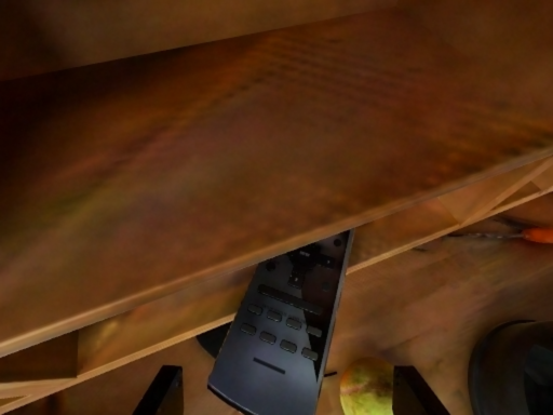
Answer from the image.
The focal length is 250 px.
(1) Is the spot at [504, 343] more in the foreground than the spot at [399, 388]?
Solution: no
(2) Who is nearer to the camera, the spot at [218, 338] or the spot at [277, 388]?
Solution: the spot at [277, 388]
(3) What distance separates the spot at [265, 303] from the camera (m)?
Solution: 0.130 meters
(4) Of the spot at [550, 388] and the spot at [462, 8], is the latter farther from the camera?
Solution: no
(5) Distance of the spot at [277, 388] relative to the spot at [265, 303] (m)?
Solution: 0.036 meters
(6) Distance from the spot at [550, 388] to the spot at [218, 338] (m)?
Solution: 0.318 meters
